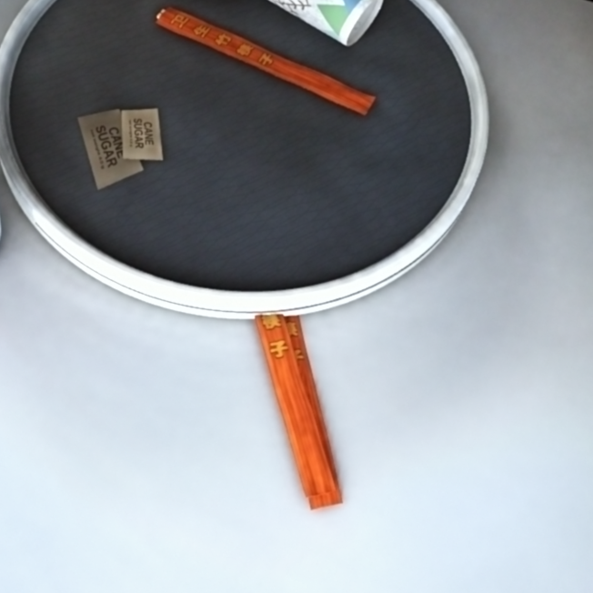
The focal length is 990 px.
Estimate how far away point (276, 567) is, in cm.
70.8
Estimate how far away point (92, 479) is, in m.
0.72
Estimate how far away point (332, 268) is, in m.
0.84
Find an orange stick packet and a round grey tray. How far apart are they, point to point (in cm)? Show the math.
Orange stick packet: at (203, 29), depth ≈ 96.8 cm
Round grey tray: at (248, 211), depth ≈ 85.8 cm
Difference in the image plane ≈ 18.1 cm
Depth difference = 96.8 − 85.8 = 11.0 cm
Straight-line distance = √(difference in the image plane² + depth difference²) = √(18.1² + 11.0²) = 21.2 cm
